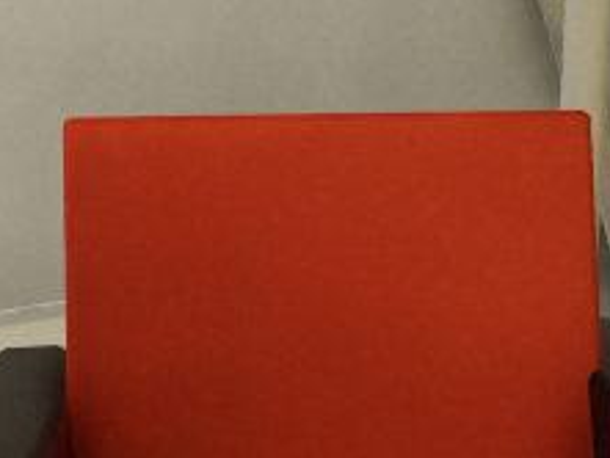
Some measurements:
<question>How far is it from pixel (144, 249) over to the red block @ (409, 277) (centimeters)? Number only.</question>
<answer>1.5</answer>
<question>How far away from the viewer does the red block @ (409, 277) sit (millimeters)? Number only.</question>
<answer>99</answer>
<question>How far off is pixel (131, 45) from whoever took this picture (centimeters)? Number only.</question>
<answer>24.2</answer>
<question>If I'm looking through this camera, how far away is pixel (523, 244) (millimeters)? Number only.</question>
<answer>100</answer>
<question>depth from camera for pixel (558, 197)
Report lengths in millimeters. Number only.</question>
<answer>100</answer>
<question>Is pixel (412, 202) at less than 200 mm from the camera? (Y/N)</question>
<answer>Y</answer>
